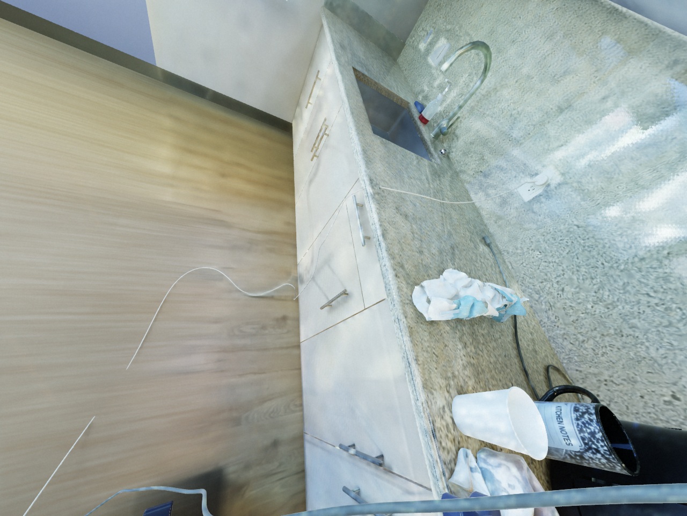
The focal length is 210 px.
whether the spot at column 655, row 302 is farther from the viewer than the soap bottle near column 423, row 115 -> Nope.
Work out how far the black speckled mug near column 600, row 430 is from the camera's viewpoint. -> 12.5 inches.
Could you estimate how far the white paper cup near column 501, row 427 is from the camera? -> 12.5 inches.
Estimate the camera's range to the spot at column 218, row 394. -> 35.7 inches.
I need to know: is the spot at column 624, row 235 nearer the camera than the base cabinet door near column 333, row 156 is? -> Yep.
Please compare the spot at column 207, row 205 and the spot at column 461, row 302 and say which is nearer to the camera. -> The spot at column 461, row 302.
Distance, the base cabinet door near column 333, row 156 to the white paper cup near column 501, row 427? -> 39.8 inches.
